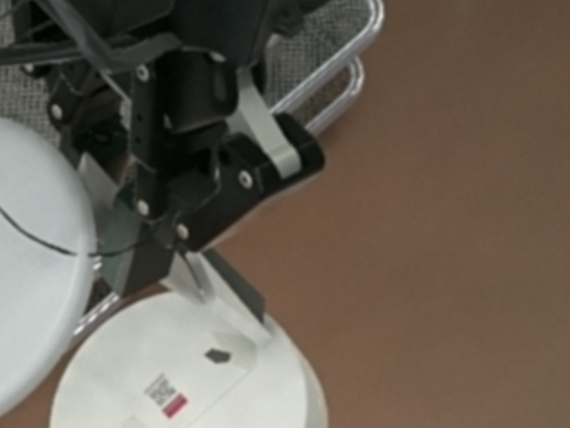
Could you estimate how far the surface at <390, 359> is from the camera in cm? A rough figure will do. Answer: 115
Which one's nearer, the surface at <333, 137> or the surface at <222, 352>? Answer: surface at <222, 352>
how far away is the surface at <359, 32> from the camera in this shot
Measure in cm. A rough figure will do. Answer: 115
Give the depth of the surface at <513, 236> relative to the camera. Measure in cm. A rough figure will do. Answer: 119
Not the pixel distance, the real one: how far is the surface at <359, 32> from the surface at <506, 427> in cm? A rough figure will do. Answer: 22
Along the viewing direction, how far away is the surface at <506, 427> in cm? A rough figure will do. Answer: 113
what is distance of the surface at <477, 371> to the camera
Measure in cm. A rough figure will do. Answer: 115
